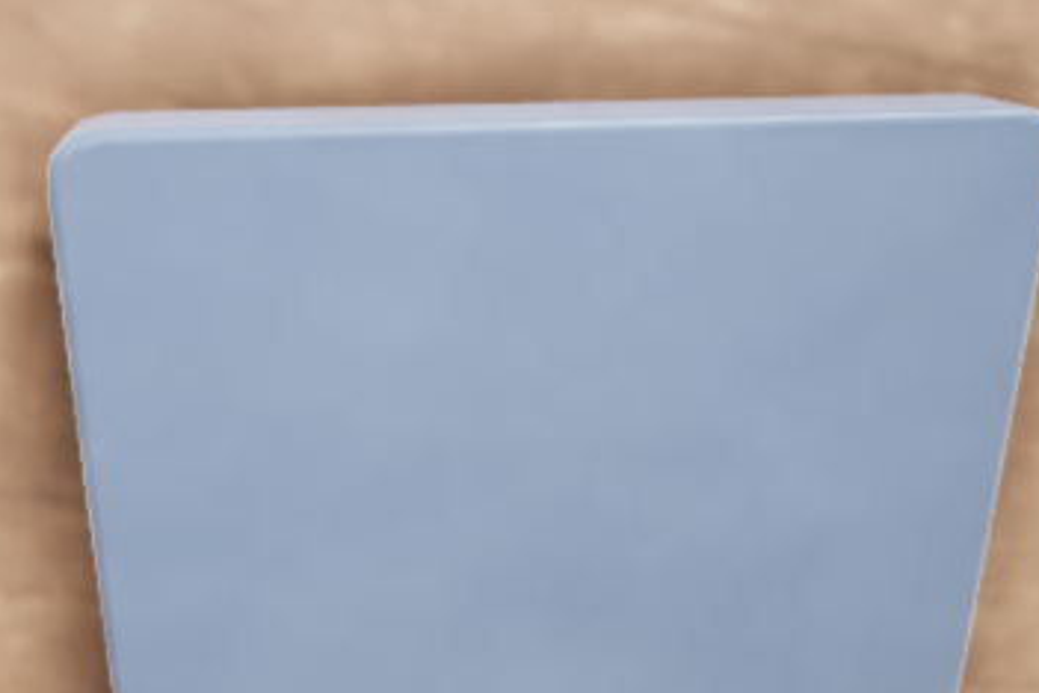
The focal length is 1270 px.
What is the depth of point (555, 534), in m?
0.142
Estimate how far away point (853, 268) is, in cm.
13.5
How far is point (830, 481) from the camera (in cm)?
14.5
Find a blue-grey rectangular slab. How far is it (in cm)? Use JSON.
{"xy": [560, 401], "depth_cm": 13.6}
